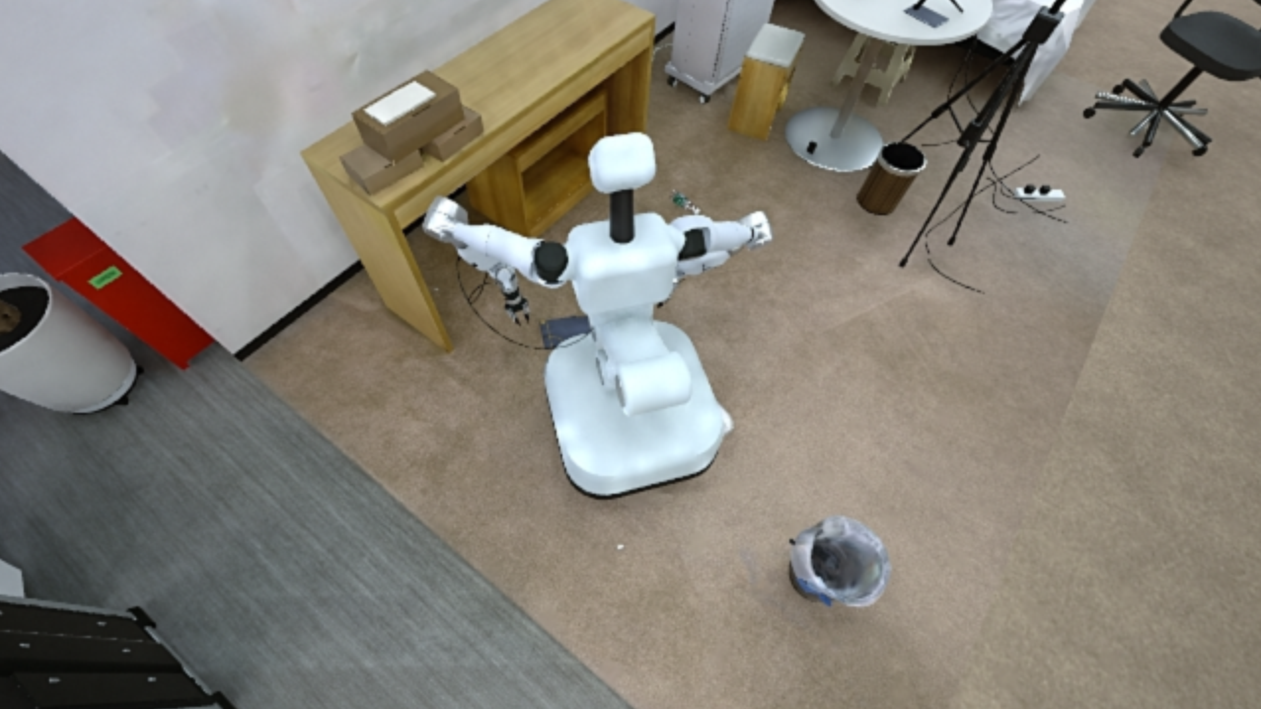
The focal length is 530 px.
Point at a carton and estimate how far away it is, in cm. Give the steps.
Pixel: (391, 149)
Endpoints: (363, 143), (457, 89)
Apparent span = √((457 − 363)² + (143 − 89)²) = 108 px
Physical span ≈ 32.2 cm
Distance = focal length × physical span / apparent span = 530 × 32.2 / 108 = 158.0 cm
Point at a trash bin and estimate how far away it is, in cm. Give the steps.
Pixel: (859, 557)
Endpoints: (840, 515), (840, 602)
Apparent span = 602 − 515 = 87 px
Physical span ≈ 25.9 cm
Distance = focal length × physical span / apparent span = 530 × 25.9 / 87 = 157.8 cm
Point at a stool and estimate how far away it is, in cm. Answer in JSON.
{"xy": [760, 89], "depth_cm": 271.8}
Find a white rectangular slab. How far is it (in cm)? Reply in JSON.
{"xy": [399, 107], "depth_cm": 150.4}
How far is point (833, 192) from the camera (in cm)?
275.7
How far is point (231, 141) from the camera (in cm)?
171.7
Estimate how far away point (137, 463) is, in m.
1.981
